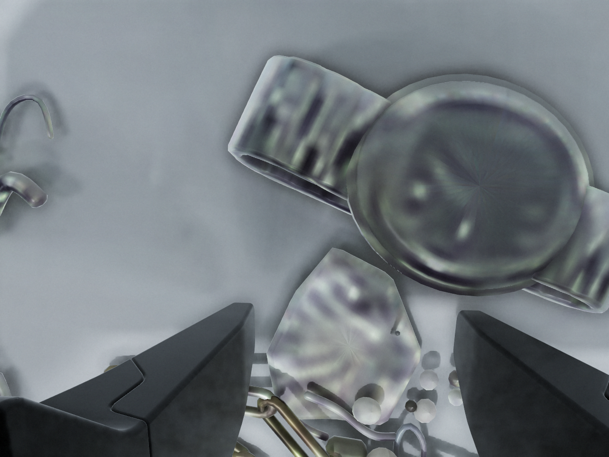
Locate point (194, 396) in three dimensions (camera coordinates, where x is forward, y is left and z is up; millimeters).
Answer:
(73, 15, -22)

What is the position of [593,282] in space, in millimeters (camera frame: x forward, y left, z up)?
(103, -53, -10)

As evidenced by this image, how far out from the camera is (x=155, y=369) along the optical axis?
0.074m

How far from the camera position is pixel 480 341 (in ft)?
0.303

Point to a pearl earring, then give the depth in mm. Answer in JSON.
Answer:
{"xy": [361, 410], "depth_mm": 114}

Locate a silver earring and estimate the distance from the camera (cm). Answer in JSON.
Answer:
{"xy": [30, 192], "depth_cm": 11.3}

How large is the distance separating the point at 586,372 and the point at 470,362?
2.4 cm

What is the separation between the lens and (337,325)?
0.118 meters

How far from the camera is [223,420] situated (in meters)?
0.088

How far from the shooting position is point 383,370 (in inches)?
4.67

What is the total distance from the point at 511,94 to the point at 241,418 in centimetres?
7.5

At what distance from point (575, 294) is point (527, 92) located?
0.126 feet

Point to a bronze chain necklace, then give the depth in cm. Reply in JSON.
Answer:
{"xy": [265, 400], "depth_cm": 11.4}

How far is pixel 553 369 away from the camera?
7.7 cm

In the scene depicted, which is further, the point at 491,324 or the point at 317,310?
the point at 317,310

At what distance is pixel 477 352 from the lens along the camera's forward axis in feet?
0.308

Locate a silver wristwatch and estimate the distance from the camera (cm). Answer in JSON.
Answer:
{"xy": [419, 173], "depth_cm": 9.9}

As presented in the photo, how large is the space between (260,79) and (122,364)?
5.7 cm

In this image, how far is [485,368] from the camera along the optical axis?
0.298 feet
